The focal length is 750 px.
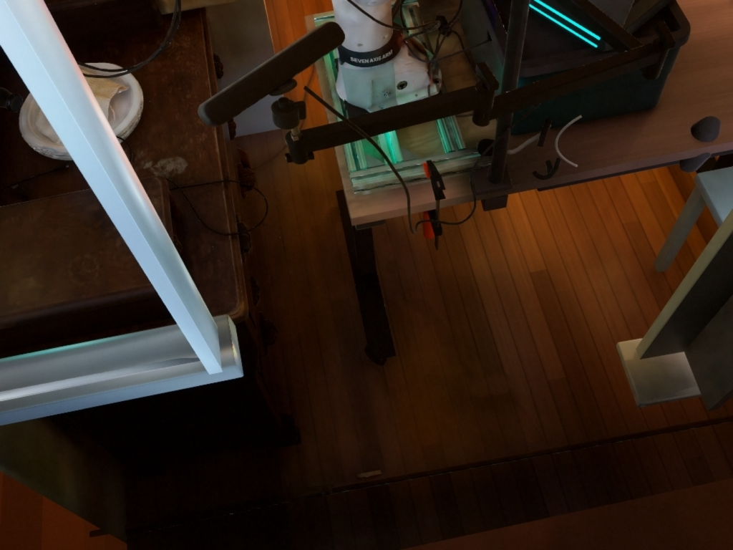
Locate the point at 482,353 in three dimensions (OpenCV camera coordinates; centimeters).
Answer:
(34.4, 23.2, 221.7)

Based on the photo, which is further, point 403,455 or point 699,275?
point 403,455

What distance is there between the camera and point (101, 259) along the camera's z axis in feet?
4.231

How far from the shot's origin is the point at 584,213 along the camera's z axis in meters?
2.444

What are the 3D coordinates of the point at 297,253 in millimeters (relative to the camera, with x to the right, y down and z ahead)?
(-224, -71, 2427)

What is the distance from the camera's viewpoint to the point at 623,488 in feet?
6.568

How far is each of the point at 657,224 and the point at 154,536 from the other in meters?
1.776

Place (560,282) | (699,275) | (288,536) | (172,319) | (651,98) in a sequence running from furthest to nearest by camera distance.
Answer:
(560,282) → (288,536) → (651,98) → (172,319) → (699,275)

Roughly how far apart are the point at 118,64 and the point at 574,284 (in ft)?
4.740

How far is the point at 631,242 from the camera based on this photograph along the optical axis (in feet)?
7.809

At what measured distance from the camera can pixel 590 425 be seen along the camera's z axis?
6.865 feet

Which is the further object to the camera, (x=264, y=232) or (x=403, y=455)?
(x=264, y=232)

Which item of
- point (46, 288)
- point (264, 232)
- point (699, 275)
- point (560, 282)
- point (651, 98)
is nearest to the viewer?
point (699, 275)

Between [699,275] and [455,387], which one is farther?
[455,387]

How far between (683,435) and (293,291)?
1.207 m

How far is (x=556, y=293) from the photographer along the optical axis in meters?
2.303

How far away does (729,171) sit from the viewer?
1.937 meters

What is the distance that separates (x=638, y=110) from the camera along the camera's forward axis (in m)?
1.563

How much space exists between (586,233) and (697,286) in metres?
1.206

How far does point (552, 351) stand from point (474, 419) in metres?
0.317

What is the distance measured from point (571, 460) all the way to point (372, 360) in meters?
0.606

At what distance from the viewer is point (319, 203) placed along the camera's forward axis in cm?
252.0

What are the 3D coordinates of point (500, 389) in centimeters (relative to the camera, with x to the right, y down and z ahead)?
(38.4, 33.1, 215.8)
